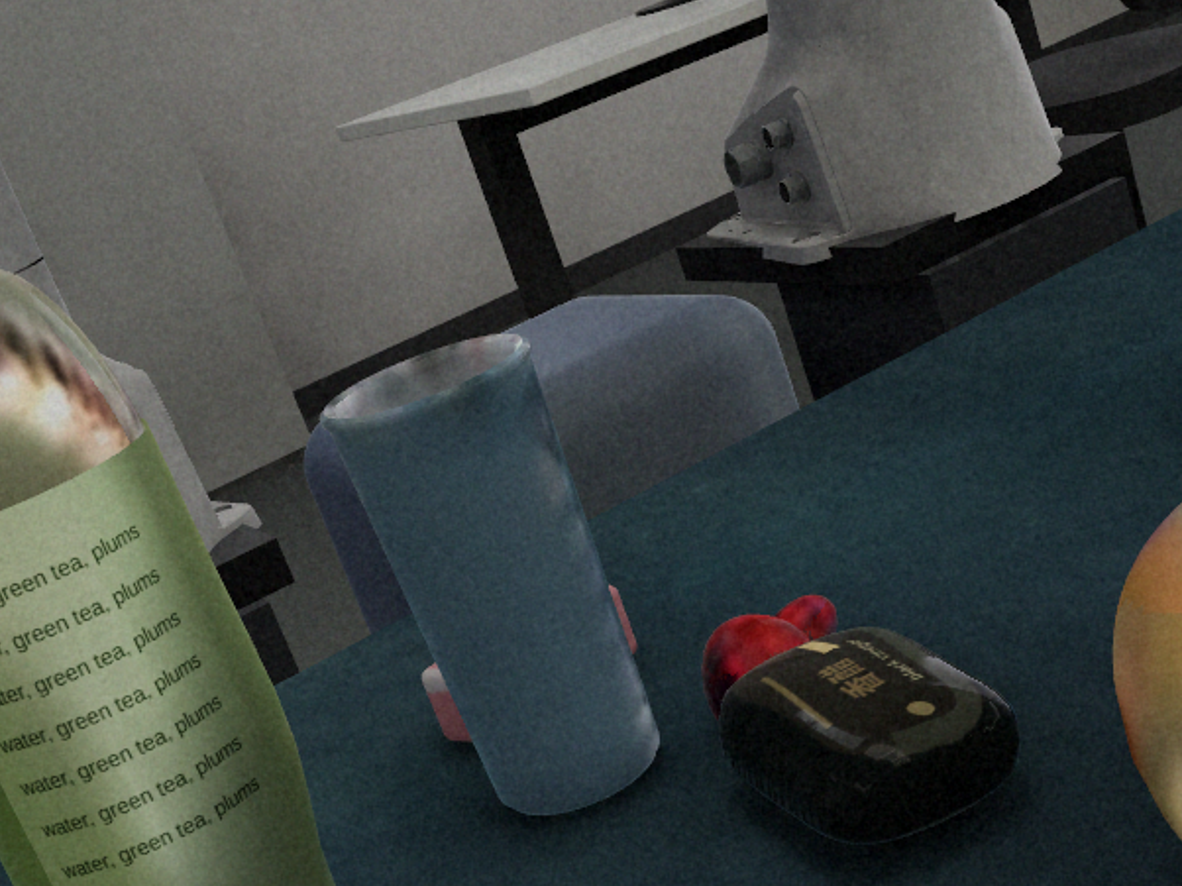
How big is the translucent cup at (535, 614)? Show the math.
True size ≈ 12.5 cm
Endpoints: (413, 357), (619, 791)
Size in the image = √((619 - 413)² + (791 - 357)²) = 480 px
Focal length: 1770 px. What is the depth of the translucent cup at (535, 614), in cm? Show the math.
Distance from the camera = focal length · true size / size in the image = 1770 · 12.5 / 480 = 46.1 cm
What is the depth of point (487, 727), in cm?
45.1
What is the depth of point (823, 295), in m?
0.962
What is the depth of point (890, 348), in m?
0.932
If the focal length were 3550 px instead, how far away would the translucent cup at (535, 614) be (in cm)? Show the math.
Distance from the camera = focal length · true size / size in the image = 3550 · 12.5 / 480 = 92.4 cm
